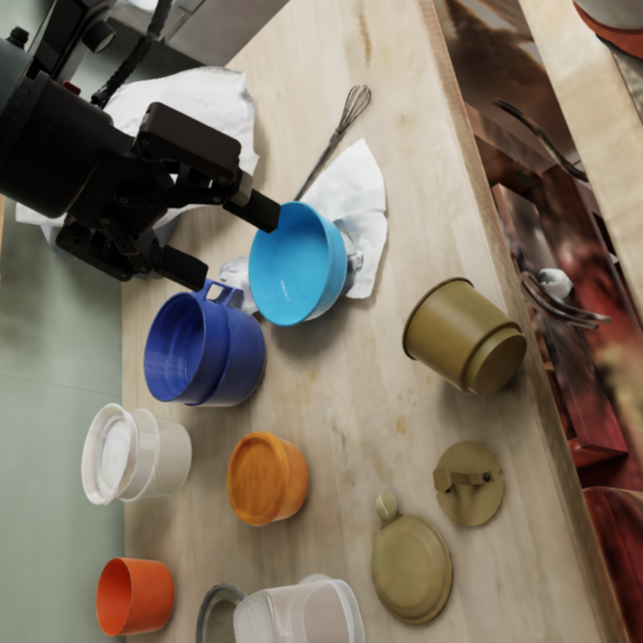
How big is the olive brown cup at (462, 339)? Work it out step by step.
Actual size ≈ 8.3 cm
Opposite edges: (418, 301), (509, 380)
Apparent size = √((509 - 418)² + (380 - 301)²) = 121 px
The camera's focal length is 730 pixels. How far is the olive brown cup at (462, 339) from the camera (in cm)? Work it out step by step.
Depth = focal length × actual size / apparent size = 730 × 8.3 / 121 = 50.1 cm
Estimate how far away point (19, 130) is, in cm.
39.5
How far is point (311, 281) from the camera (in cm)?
68.5
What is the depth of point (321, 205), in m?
0.70
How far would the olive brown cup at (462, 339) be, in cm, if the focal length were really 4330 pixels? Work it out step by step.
Depth = focal length × actual size / apparent size = 4330 × 8.3 / 121 = 297.0 cm
